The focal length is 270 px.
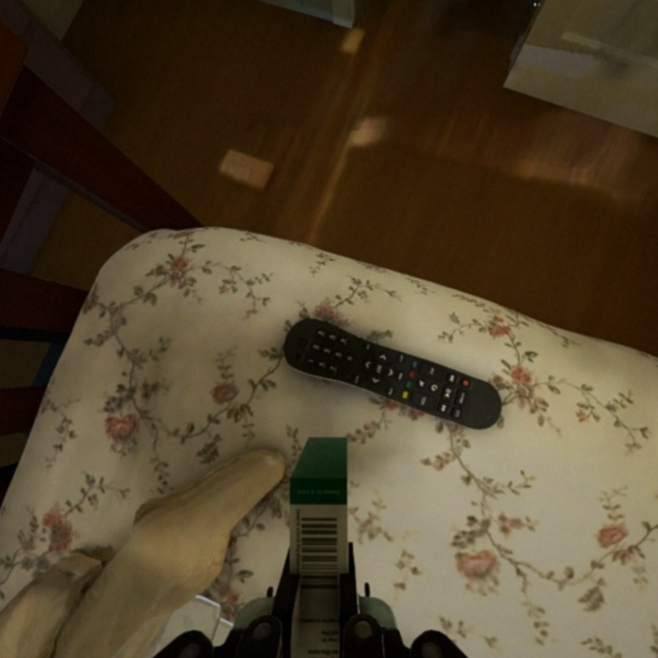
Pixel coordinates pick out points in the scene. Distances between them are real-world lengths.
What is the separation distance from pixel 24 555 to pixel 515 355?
51.1cm

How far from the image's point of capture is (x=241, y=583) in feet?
0.793

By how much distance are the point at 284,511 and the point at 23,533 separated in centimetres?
26.6

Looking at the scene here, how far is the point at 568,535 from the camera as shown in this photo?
8.08 inches

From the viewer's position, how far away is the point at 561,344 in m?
0.253

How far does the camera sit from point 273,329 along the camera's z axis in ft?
0.878

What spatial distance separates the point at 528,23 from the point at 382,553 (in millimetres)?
1681

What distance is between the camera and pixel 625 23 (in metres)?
0.811

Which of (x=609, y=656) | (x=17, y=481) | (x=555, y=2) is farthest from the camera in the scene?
(x=555, y=2)

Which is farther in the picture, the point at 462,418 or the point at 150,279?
the point at 150,279

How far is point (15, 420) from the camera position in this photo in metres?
0.290

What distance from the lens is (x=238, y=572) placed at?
0.797ft

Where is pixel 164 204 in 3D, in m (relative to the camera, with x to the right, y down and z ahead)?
(-0.211, -0.159, 0.368)

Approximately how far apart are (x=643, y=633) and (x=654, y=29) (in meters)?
1.468

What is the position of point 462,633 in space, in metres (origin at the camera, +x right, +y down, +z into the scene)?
(0.118, 0.267, 0.214)

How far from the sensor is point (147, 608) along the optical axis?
21.5 cm
